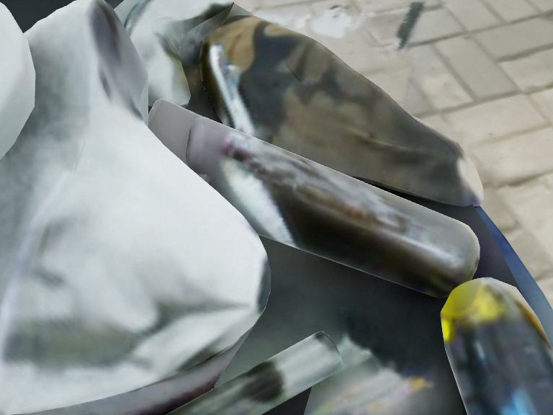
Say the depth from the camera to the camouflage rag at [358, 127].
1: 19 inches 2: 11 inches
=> 2
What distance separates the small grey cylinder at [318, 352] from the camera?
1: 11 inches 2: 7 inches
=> 2
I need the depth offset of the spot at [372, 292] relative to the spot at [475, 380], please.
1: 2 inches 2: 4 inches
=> 1
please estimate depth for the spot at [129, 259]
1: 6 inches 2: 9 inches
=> 1
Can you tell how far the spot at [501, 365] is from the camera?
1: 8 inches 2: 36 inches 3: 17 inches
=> 1
